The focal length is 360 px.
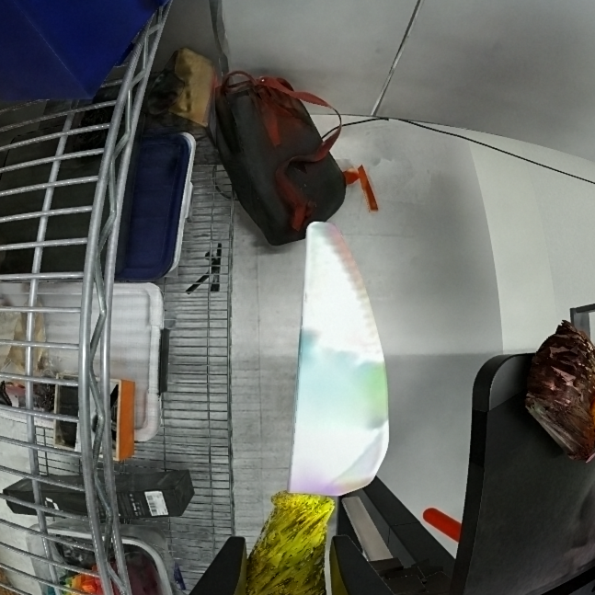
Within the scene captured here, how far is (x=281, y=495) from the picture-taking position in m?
0.080

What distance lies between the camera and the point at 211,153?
76.8 cm

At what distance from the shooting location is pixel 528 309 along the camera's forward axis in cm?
95.8

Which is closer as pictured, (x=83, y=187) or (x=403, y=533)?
(x=403, y=533)

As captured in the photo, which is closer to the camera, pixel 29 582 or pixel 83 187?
pixel 83 187

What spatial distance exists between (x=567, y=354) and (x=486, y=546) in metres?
0.096

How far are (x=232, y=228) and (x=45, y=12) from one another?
2.278 ft

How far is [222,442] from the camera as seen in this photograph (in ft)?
2.752

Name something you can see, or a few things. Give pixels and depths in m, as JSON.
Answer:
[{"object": "knife", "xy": [287, 554], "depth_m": 0.073}, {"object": "long black box", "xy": [131, 497], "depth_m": 0.559}, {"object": "rucksack", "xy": [295, 177], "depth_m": 0.763}]

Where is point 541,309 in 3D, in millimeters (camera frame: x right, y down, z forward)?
(786, 37, 962)

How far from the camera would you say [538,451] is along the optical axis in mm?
132

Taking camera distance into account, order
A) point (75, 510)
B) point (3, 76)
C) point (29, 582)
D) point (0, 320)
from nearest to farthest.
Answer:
point (3, 76), point (0, 320), point (75, 510), point (29, 582)

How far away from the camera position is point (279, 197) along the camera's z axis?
0.728 m

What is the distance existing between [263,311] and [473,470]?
785mm

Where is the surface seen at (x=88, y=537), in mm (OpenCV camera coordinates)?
(-422, 496, 523)

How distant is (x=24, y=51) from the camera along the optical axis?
0.391ft

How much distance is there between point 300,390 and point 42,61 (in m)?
0.214

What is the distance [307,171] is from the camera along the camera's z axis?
0.801 meters
